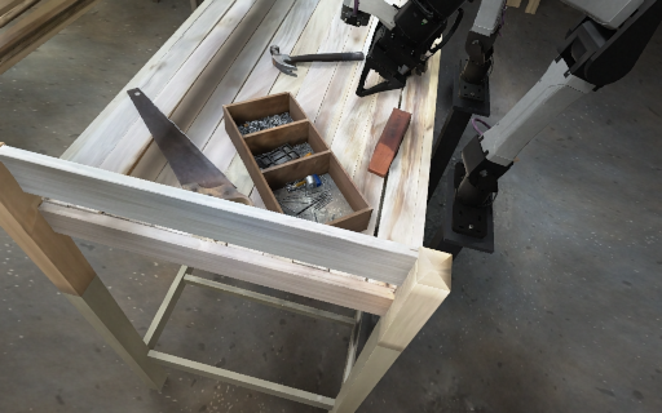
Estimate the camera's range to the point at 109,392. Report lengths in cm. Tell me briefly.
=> That's 167.0 cm.
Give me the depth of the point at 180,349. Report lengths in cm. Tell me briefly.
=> It's 180.7 cm away.
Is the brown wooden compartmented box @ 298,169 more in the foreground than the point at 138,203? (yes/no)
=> no
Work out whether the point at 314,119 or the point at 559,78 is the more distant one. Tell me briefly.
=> The more distant is the point at 314,119.
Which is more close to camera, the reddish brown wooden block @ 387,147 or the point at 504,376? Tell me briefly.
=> Looks like the reddish brown wooden block @ 387,147.
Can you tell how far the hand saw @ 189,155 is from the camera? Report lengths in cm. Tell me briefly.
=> Its depth is about 88.6 cm.
